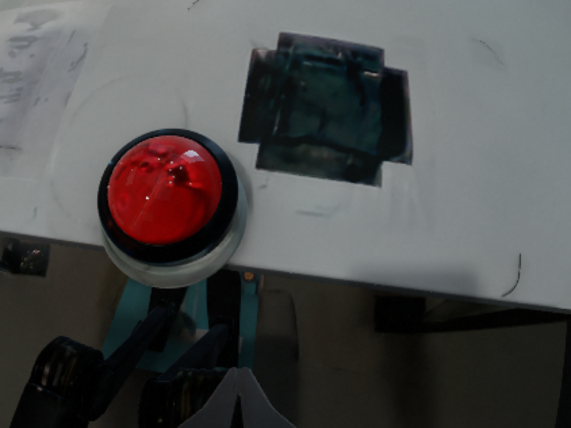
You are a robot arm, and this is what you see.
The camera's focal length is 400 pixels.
**Question:** By how much does the camera's distance to point (x=430, y=352) exceed its distance to the red button near (x=176, y=193)? (in metres)
**Answer:** 0.770

**Question:** How far off is the red button near (x=176, y=193) from point (x=295, y=44)? (in metres)
**Answer:** 0.210

**Question:** In terms of distance to the camera, which is greater: point (x=297, y=362) or point (x=227, y=266)?
**Answer:** point (x=297, y=362)

**Question:** How far is point (x=172, y=300) located from point (x=368, y=306)? (in metres)
**Answer:** 0.515

**Question:** which is deeper point (x=295, y=44) or point (x=172, y=300)
**Answer:** point (x=172, y=300)

